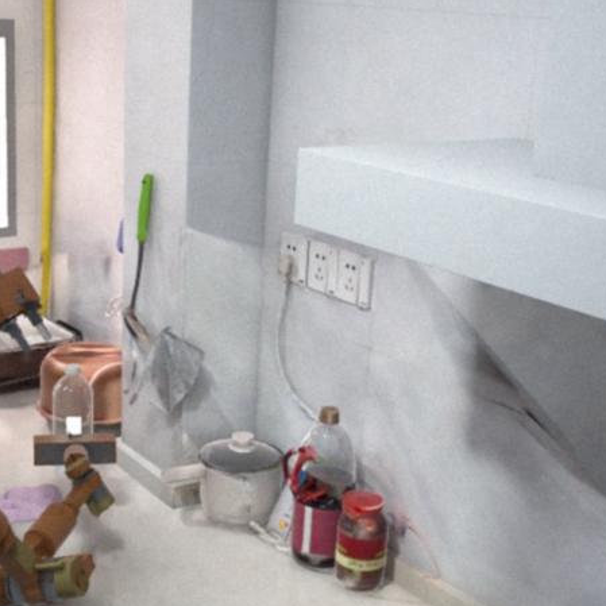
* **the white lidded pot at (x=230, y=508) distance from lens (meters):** 2.19
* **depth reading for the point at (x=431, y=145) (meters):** 1.60
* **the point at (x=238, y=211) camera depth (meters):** 2.23
